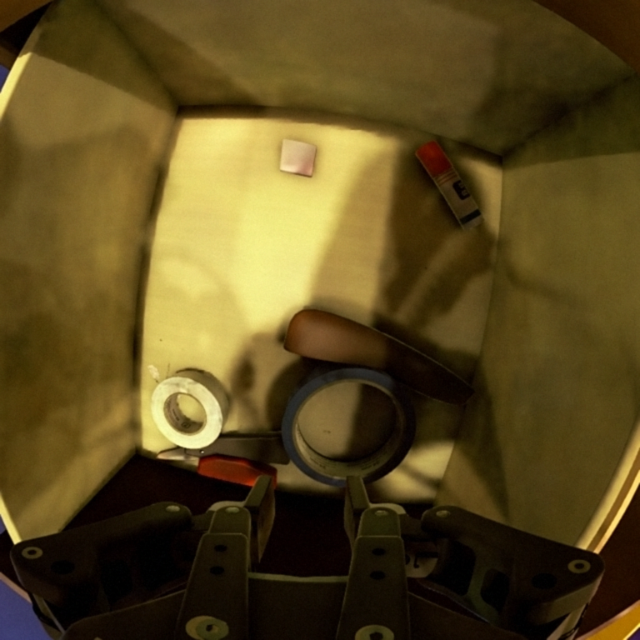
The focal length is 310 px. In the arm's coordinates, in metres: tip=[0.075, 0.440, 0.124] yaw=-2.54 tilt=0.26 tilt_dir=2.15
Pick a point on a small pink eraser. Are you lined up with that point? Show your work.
Small pink eraser: at (299, 152)
Spot straight below the gripper: (314, 410)
Gap right in the picture ~ -0.011 m
Gap up in the picture ~ 0.191 m
Picture right, in the arm's axes = (cos(yaw), sin(yaw)) = (cos(-2.54), sin(-2.54)) = (-0.824, -0.566)
Picture up, in the arm's axes = (-sin(yaw), cos(yaw)) = (0.566, -0.824)
Move = gap right * picture right + gap up * picture up = -0.011 * (-0.824, -0.566) + 0.191 * (0.566, -0.824) = (0.117, -0.151) m
New position = tip + move = (0.075, 0.440) + (0.117, -0.151) = (0.192, 0.289) m
Distance to move = sqrt(0.117**2 + (-0.151)**2) = 0.191 m
Lined up (within 0.02 m)? 0.191 >= 0.02, so no
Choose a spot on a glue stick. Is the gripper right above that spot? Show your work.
Glue stick: at (469, 211)
Spot straight below the gripper: (314, 410)
Gap right in the picture ~ 0.110 m
Gap up in the picture ~ 0.149 m
Picture right, in the arm's axes = (cos(yaw), sin(yaw)) = (cos(-2.54), sin(-2.54)) = (-0.824, -0.566)
Picture up, in the arm's axes = (-sin(yaw), cos(yaw)) = (0.566, -0.824)
Move = gap right * picture right + gap up * picture up = 0.110 * (-0.824, -0.566) + 0.149 * (0.566, -0.824) = (-0.006, -0.185) m
New position = tip + move = (0.075, 0.440) + (-0.006, -0.185) = (0.069, 0.255) m
Distance to move = sqrt((-0.006)**2 + (-0.185)**2) = 0.185 m
Lined up (within 0.02 m)? 0.185 >= 0.02, so no
